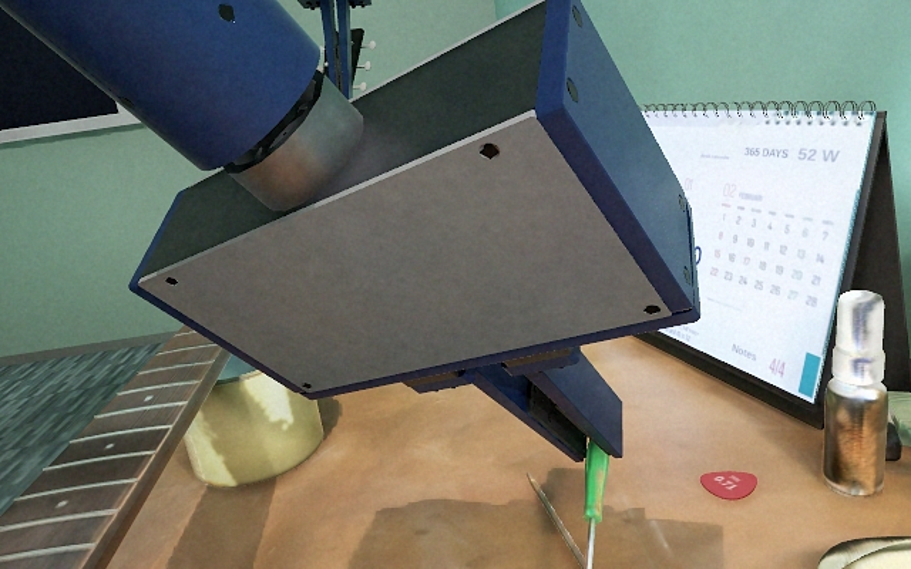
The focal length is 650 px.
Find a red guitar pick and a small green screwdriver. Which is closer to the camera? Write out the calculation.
Red guitar pick: pixel (736, 490), depth ≈ 36.1 cm
Small green screwdriver: pixel (594, 504), depth ≈ 26.2 cm
Depths: 26.2 < 36.1
Closer: small green screwdriver
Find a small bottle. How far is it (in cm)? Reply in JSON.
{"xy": [863, 437], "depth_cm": 33.2}
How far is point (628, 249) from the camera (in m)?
0.158
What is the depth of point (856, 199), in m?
0.376
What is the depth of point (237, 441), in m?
0.425
